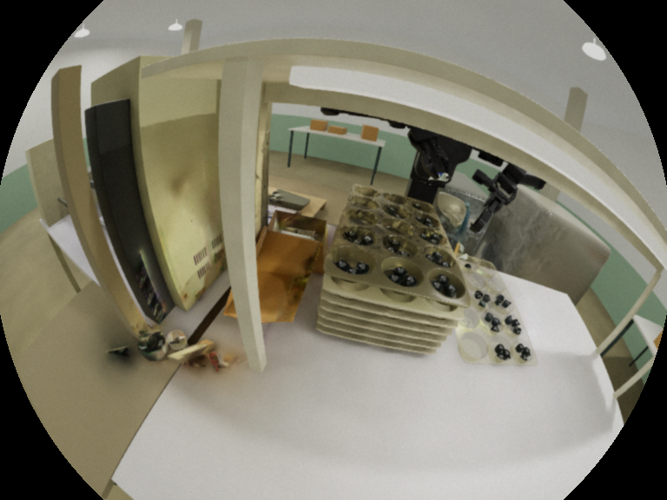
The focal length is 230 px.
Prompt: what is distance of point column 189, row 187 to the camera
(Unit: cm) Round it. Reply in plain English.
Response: Point column 189, row 187 sits 48 cm from the camera.

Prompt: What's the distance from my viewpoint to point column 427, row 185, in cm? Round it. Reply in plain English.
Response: The range from the camera to point column 427, row 185 is 112 cm.

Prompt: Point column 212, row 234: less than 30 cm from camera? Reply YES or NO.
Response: NO

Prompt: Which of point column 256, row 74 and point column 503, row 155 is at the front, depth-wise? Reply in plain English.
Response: Of point column 256, row 74 and point column 503, row 155, nearest the camera position is point column 256, row 74.

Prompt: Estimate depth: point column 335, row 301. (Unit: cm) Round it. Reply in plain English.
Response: Looking through the camera, point column 335, row 301 is about 50 cm away.

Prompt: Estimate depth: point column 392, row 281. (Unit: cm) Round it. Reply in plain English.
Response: Seen from the camera, point column 392, row 281 lies at a depth of 50 cm.

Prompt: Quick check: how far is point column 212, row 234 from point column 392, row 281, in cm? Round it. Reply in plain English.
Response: As the crow flies, point column 212, row 234 to point column 392, row 281 is 51 cm.

